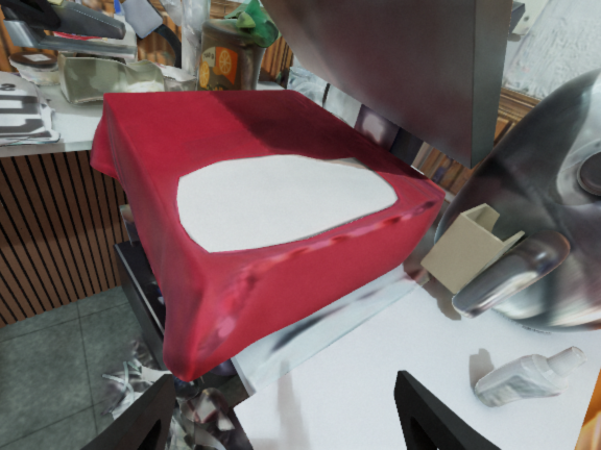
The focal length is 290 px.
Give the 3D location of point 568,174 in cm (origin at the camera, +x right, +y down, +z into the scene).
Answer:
(28.6, -5.5, 33.9)

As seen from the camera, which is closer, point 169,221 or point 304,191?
point 169,221

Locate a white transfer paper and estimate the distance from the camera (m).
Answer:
(269, 191), 0.347 m

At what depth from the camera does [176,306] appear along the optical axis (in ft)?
0.838

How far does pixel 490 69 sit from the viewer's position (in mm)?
276

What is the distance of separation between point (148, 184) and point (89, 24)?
0.799 ft

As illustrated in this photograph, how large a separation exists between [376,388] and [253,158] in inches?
12.11

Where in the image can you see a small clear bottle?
(532, 374)

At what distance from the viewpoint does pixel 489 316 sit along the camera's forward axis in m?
0.450

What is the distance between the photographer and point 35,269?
897mm

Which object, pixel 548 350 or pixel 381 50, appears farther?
pixel 548 350

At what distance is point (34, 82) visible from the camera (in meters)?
0.564

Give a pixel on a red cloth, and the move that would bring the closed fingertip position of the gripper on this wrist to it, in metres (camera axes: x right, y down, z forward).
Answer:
[205,130], offset (-0.133, -0.201, 0.300)

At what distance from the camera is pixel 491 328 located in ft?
1.418

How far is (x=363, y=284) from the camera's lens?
1.382 ft

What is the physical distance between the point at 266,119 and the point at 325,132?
0.103 meters

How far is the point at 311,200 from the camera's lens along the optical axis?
1.161 ft

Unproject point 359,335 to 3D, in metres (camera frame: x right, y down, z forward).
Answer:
(0.068, 0.133, 0.359)

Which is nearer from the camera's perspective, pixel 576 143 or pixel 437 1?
pixel 437 1

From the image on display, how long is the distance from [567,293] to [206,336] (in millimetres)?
409
